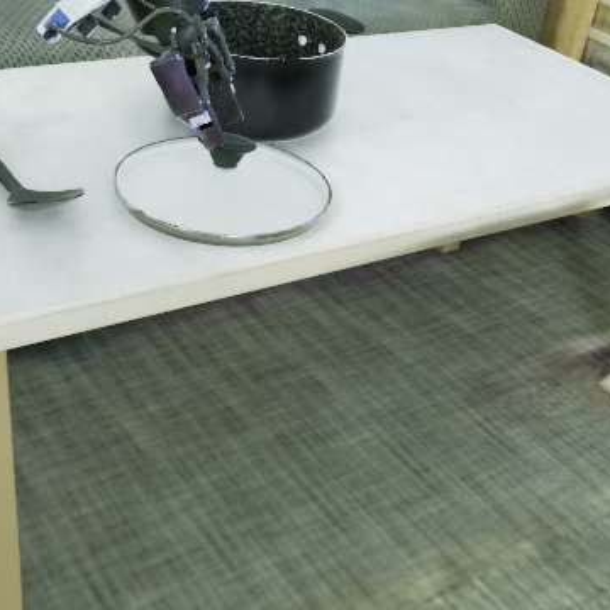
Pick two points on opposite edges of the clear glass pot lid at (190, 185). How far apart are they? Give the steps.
Actual size ≈ 23.1 cm
Opposite edges: (113, 174), (330, 205)
Size in pixels = sqrt((330 - 113)^2 + (205 - 174)^2) = 219 px
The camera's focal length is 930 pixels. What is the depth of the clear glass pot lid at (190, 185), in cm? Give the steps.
Depth = focal length * actual size / size in pixels = 930 * 23.1 / 219 = 98.1 cm
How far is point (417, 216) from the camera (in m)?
1.005
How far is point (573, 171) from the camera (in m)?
1.147
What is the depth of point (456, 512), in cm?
125.6
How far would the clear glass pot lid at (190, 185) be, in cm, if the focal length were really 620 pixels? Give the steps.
Depth = focal length * actual size / size in pixels = 620 * 23.1 / 219 = 65.4 cm
